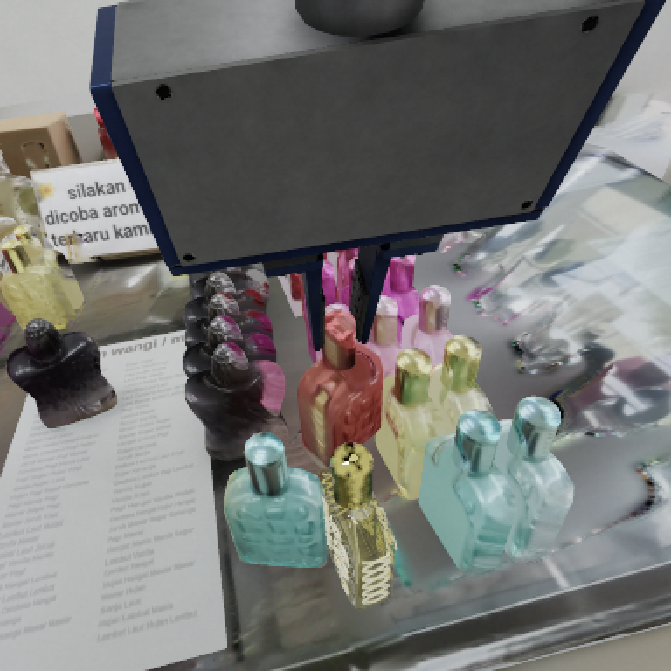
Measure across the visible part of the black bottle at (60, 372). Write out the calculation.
True size ≈ 7.0 cm
Edges: (19, 387), (99, 358)
Size in the image = √((99 - 19)² + (387 - 358)²) = 85 px
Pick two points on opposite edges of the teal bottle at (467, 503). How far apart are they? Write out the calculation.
True size ≈ 8.7 cm
Edges: (453, 431), (482, 571)
Size in the image = √((482 - 453)² + (571 - 431)²) = 143 px
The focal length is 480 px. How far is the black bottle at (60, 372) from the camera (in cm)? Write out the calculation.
Distance from the camera = focal length × true size / size in the image = 480 × 7.0 / 85 = 39.5 cm
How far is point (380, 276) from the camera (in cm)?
23.1
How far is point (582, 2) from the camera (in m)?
0.127
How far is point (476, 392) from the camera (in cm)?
31.4
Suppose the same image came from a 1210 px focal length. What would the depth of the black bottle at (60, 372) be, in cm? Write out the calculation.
Distance from the camera = focal length × true size / size in the image = 1210 × 7.0 / 85 = 99.6 cm
